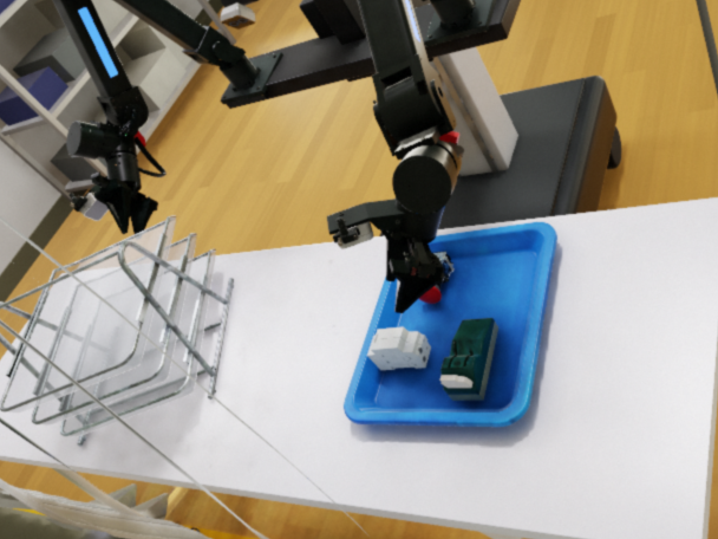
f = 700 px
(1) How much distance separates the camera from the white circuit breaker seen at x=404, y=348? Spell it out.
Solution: Nine hundred four millimetres.
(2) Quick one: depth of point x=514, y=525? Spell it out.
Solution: Seven hundred twenty-five millimetres.
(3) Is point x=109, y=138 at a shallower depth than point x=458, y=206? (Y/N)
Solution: Y.
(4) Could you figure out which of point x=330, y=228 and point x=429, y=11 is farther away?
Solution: Point x=429, y=11.
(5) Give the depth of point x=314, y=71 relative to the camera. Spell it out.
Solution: One thousand three hundred ninety-seven millimetres.
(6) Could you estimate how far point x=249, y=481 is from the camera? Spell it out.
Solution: Nine hundred fifty-four millimetres.
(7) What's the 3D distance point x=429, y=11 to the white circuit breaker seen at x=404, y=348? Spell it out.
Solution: Seven hundred fourteen millimetres.
